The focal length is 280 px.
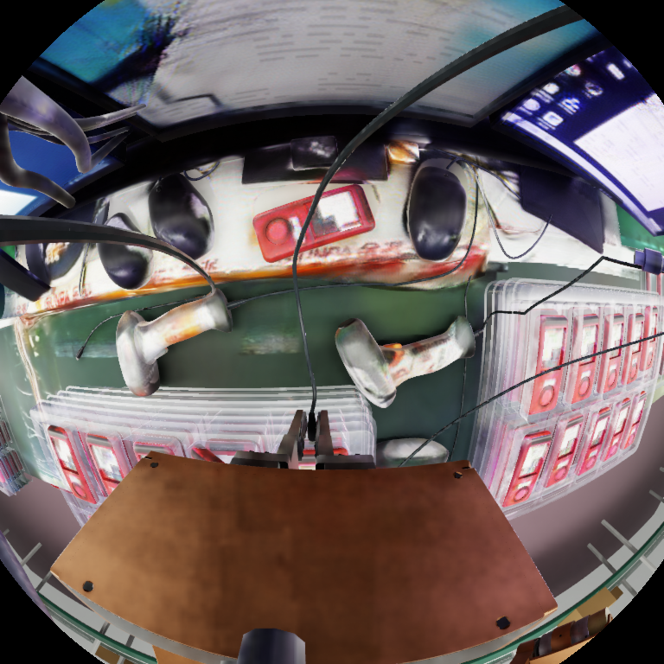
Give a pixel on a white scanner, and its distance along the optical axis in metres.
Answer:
(151, 341), 0.247 metres

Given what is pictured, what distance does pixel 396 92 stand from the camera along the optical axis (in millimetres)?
156

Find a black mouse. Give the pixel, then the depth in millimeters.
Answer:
(449, 206), 224 millimeters

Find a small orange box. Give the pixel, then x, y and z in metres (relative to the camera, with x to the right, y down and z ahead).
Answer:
[399,149], at (0.068, -0.186, 0.234)

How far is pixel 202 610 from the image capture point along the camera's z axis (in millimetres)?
41

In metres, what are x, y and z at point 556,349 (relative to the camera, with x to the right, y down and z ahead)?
(0.251, 0.020, 0.239)

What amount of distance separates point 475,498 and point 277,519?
0.074 metres

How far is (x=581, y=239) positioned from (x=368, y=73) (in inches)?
14.19

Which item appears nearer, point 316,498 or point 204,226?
point 316,498

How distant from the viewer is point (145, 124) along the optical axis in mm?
144

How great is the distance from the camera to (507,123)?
0.177 meters

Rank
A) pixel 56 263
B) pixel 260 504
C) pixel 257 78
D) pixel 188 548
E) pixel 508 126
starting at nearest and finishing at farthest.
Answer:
pixel 188 548
pixel 260 504
pixel 257 78
pixel 508 126
pixel 56 263

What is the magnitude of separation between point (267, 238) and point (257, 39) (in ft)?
0.580

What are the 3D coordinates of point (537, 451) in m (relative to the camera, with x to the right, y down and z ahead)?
(0.260, 0.151, 0.260)

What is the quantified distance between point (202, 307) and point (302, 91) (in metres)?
0.217

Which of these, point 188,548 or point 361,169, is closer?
point 188,548

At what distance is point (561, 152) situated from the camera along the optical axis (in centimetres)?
18.4

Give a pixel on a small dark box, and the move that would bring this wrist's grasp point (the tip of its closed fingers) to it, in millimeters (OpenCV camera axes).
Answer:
(311,148), offset (-5, -239, 34)

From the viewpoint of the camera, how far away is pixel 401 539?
0.070 m

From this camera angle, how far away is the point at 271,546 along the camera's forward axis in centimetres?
6.8

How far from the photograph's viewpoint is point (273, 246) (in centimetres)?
24.7

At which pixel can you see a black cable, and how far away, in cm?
[474,57], 2.5 cm
